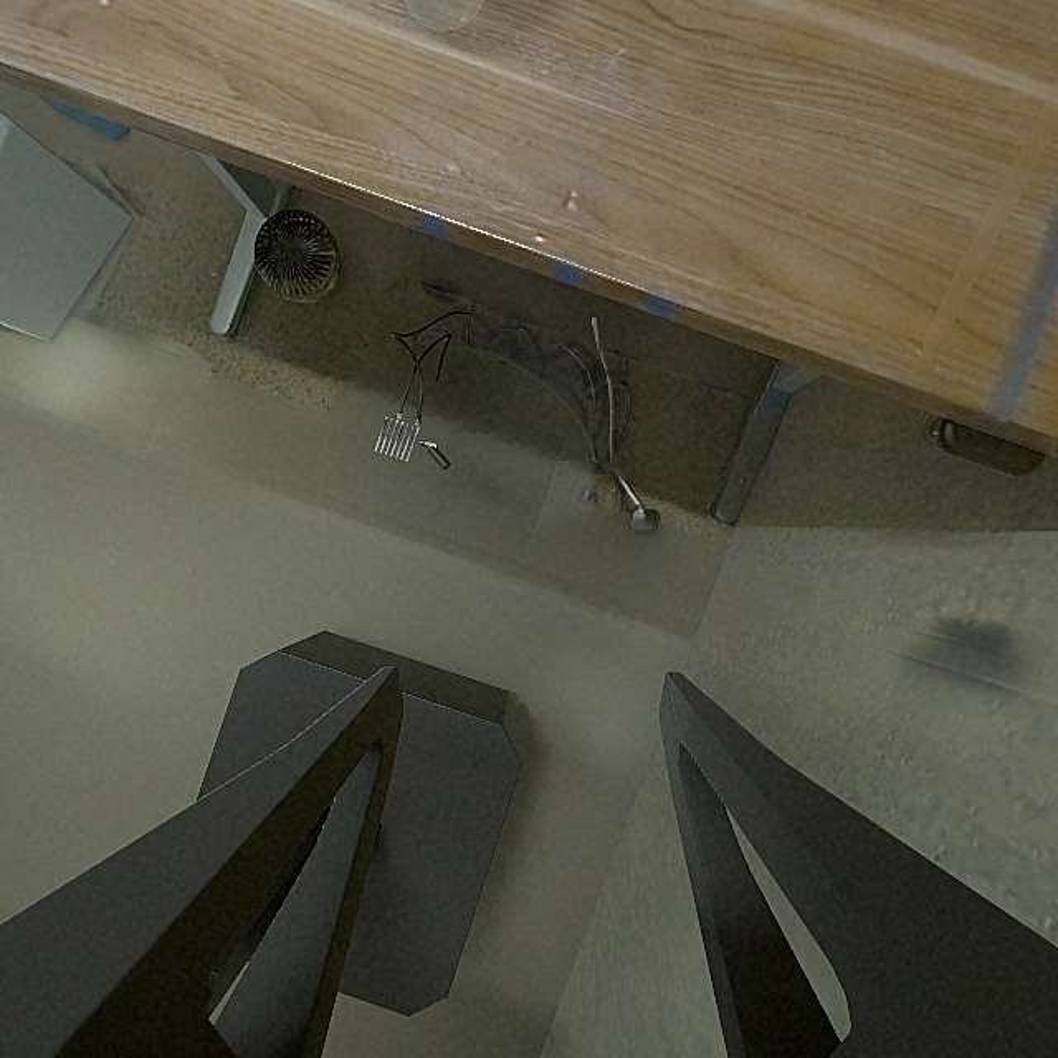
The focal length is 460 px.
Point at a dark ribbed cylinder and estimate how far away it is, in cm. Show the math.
Pixel: (305, 260)
Opposite edges: (254, 256), (340, 256)
Size in the image = 340 − 254 = 86 px
Real size ≈ 22.1 cm
Distance = focal length × real size ÷ size in the image = 460 × 22.1 ÷ 86 = 118.2 cm
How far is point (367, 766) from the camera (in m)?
0.093
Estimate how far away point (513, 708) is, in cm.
108.6
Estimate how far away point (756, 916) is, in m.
0.077
